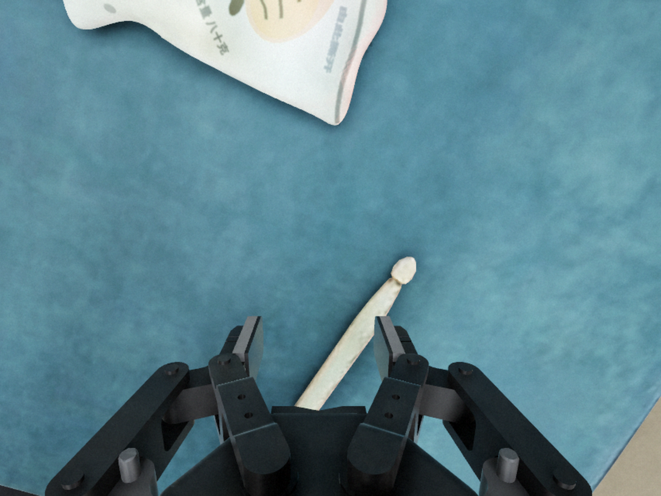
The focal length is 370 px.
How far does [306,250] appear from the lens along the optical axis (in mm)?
244

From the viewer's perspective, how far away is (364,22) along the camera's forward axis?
192 mm

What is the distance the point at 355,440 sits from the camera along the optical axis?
98 mm

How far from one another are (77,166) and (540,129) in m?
0.281

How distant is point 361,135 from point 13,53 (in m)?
0.203

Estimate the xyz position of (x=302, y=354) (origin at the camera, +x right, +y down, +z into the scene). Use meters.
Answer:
(-0.020, 0.076, 0.266)

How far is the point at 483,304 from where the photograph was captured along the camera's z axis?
0.850 ft

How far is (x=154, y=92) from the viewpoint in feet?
0.704

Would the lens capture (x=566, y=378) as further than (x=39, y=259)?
Yes

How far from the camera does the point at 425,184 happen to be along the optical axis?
0.235 metres

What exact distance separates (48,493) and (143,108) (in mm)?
195

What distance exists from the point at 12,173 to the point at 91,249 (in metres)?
0.063

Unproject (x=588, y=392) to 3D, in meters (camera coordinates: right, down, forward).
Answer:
(0.189, 0.106, 0.281)

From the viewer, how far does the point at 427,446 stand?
11.47 inches

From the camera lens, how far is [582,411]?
0.286 metres

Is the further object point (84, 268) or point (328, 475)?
point (84, 268)

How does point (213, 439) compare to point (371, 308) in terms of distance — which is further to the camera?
point (213, 439)
